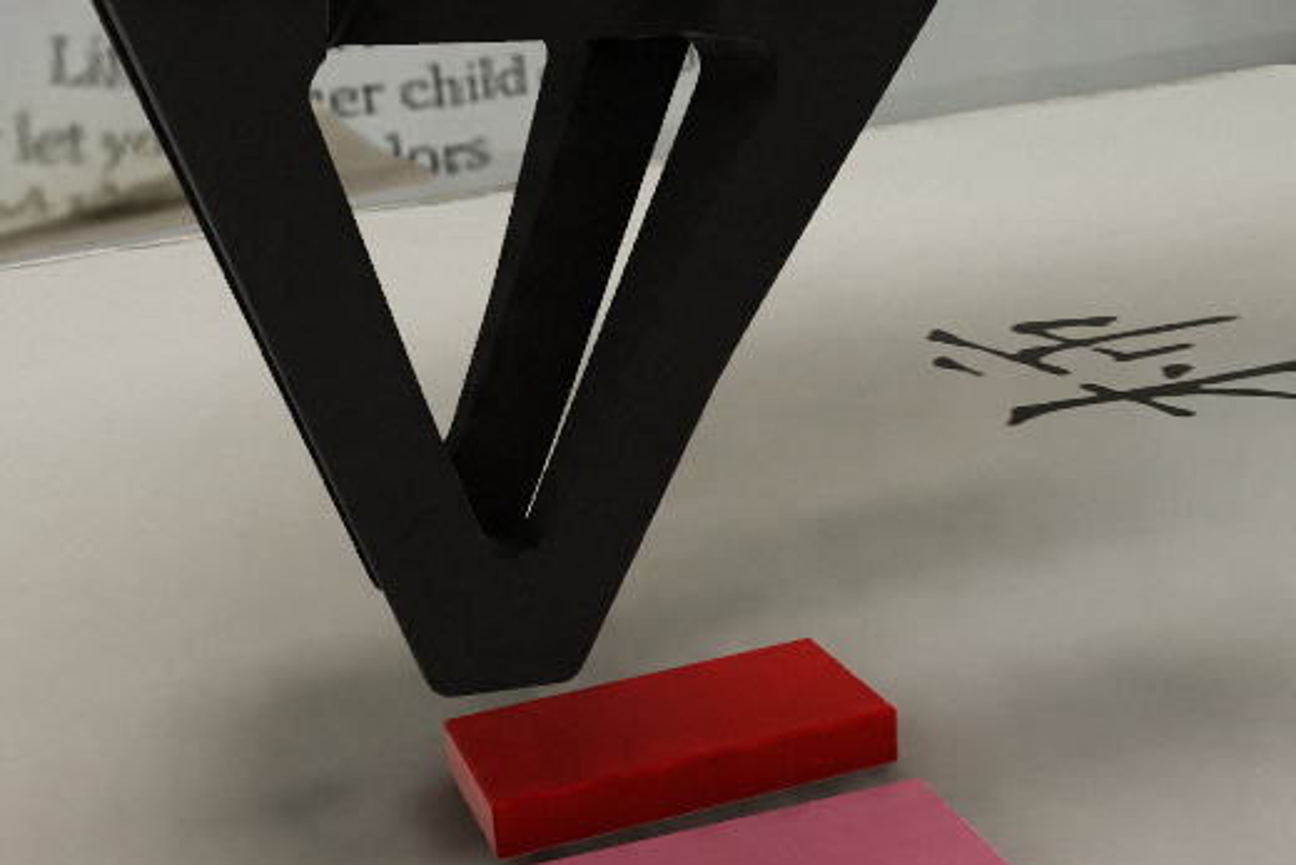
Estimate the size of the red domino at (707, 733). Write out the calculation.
Actual size ≈ 4.5 cm
Opposite edges: (463, 792), (877, 693)
Size in the image = √((877 - 463)² + (792 - 693)²) = 426 px
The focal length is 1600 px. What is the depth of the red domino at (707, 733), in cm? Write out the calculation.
Depth = focal length × actual size / size in the image = 1600 × 4.5 / 426 = 16.9 cm
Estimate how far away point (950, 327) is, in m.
0.34
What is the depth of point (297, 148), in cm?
11.7
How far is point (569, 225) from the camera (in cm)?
16.9
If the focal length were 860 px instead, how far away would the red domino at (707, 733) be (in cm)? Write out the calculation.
Depth = focal length × actual size / size in the image = 860 × 4.5 / 426 = 9.1 cm
